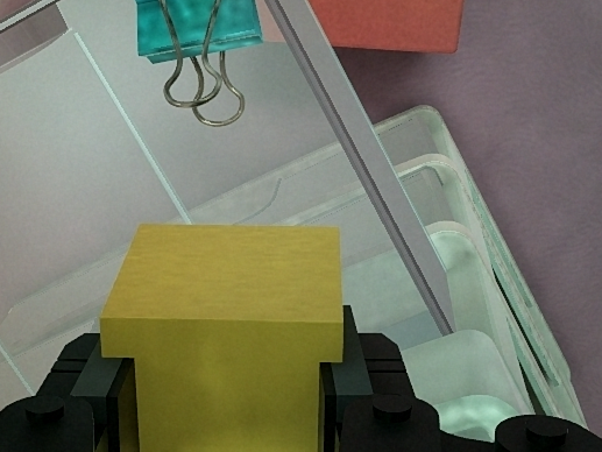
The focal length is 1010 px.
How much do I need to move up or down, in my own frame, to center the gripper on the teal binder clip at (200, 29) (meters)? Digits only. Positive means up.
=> +0.046
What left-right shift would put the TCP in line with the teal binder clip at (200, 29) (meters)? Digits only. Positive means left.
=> +0.011
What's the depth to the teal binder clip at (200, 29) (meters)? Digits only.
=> 0.262
